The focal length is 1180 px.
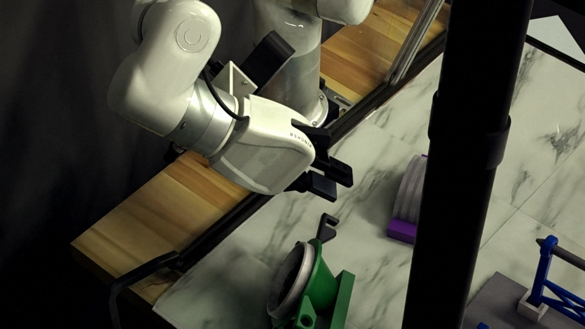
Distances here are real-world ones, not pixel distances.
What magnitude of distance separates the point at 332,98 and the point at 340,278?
39.0cm

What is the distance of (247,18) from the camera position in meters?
2.132

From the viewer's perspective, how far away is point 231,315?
1.546 meters

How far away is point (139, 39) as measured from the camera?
133.2 cm

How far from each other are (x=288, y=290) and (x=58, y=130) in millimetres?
537

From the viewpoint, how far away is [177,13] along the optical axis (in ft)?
4.149

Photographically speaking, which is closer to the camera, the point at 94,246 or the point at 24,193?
the point at 94,246

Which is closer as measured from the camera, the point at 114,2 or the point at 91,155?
the point at 114,2

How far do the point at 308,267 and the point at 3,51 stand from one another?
22.23 inches

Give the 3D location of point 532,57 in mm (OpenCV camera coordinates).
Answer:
(382, -171, 1883)

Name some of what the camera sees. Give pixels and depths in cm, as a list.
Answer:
- hopper [300, 273]: 146.2 cm
- grey rod [569, 257]: 142.2 cm
- trestle [546, 258]: 144.6 cm

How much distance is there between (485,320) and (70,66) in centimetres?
74.8

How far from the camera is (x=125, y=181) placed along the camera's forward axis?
2095 millimetres

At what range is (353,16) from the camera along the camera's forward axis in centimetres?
152.9

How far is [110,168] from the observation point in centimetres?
203.6

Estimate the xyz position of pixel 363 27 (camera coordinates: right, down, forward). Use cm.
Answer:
(11.6, -22.4, 193.4)

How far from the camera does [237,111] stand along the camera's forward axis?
4.388ft

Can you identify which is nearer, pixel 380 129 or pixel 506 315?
pixel 506 315
